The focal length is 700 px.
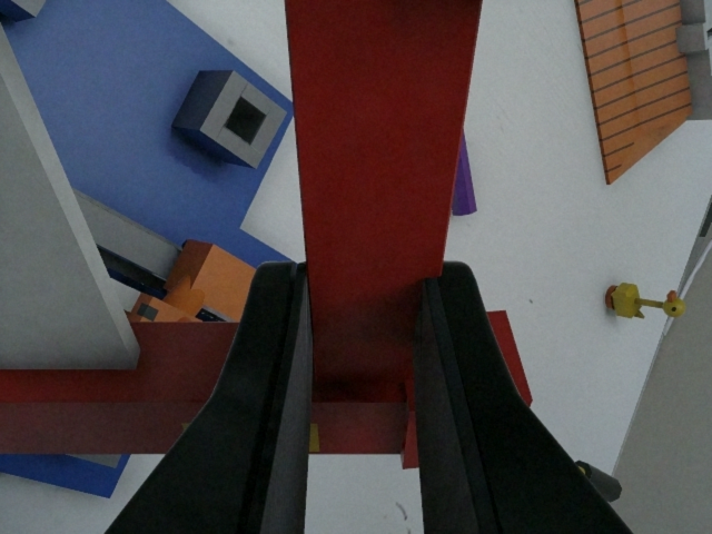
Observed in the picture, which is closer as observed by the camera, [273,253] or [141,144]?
[141,144]

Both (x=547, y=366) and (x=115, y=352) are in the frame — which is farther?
(x=547, y=366)

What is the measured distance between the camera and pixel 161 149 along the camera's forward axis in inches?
10.84

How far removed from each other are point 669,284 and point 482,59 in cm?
30.6

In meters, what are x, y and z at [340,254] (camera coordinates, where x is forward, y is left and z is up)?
(0.090, 0.002, 0.002)

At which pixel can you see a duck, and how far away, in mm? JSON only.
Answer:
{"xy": [624, 302], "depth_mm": 520}

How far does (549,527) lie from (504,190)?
0.390 meters

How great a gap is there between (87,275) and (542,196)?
405mm

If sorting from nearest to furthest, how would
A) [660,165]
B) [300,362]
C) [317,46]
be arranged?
[317,46] < [300,362] < [660,165]

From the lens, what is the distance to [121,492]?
29.5cm

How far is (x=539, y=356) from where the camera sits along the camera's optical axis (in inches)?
19.11

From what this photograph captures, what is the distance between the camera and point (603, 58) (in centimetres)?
47.9

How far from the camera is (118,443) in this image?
0.124 meters

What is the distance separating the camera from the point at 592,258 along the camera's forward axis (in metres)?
0.516

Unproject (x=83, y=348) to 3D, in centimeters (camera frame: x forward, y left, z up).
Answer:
(11.2, 4.4, -1.3)

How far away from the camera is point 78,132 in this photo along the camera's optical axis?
0.833ft

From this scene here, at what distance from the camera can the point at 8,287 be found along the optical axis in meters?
0.099
